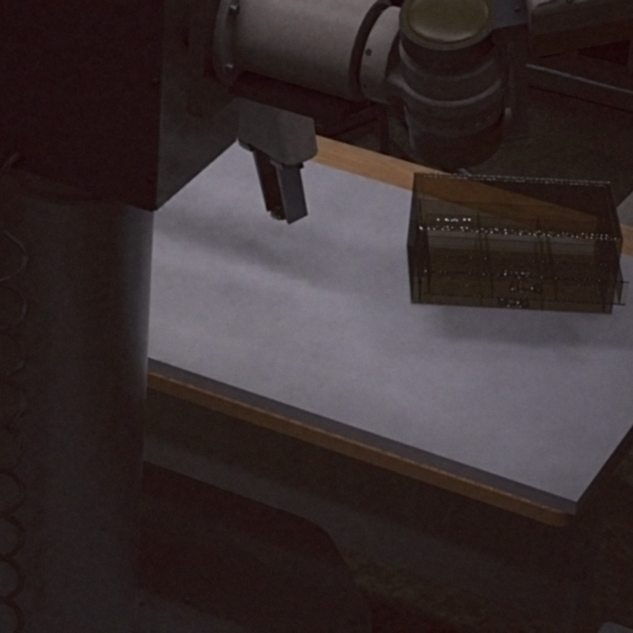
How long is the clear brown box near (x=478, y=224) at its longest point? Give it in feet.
0.8

